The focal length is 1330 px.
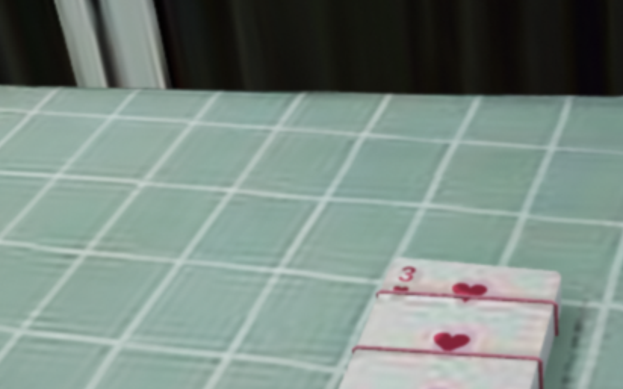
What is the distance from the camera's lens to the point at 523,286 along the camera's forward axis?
427mm

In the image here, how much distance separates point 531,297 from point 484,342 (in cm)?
2.7

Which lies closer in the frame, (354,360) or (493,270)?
(354,360)

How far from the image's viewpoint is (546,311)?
0.41m

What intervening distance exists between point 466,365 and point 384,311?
39mm

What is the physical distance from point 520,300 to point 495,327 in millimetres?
15

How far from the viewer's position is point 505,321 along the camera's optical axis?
413 millimetres

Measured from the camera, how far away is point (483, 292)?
427 mm

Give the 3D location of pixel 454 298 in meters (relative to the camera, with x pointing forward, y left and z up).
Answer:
(0.426, -0.046, -0.034)

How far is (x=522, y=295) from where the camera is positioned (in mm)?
423

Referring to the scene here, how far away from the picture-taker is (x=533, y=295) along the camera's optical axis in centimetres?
42.2

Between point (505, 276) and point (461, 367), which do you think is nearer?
point (461, 367)

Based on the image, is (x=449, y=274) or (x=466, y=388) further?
(x=449, y=274)

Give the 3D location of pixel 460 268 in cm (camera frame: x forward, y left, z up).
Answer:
(44.0, -5.0, -2.5)

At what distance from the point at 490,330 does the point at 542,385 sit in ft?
0.08

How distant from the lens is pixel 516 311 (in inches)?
16.41

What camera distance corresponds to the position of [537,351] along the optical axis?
0.40 meters

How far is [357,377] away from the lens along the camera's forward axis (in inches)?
15.73

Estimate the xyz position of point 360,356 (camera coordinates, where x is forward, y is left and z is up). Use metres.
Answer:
(0.408, -0.015, -0.050)

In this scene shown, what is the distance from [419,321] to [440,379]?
0.03m

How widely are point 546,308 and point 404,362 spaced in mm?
51
